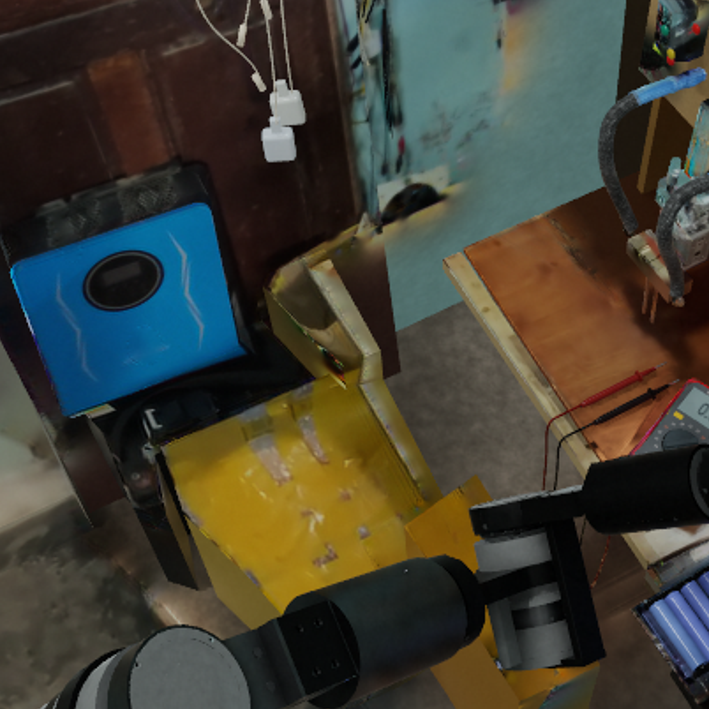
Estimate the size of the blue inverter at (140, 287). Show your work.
Real size: about 28.5 cm
Opposite edges: (28, 325), (223, 260)
Apparent size = sqrt((223 - 28)^2 + (325 - 260)^2) = 206 px
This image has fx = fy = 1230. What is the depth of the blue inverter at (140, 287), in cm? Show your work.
Distance from the camera = focal length * real size / apparent size = 1230 * 28.5 / 206 = 170.2 cm
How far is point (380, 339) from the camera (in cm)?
215.5
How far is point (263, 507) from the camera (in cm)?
174.9
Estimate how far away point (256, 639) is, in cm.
87.1
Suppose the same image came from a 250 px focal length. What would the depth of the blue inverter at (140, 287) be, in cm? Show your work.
Distance from the camera = focal length * real size / apparent size = 250 * 28.5 / 206 = 34.6 cm
